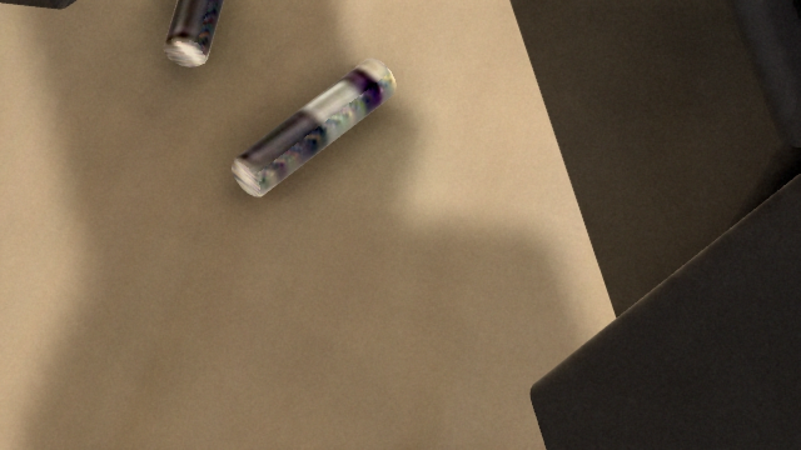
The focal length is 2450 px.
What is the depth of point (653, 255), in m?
0.309
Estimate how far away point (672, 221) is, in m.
0.303
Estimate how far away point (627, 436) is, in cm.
27.9
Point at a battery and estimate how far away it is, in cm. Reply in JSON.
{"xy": [363, 85], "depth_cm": 55.2}
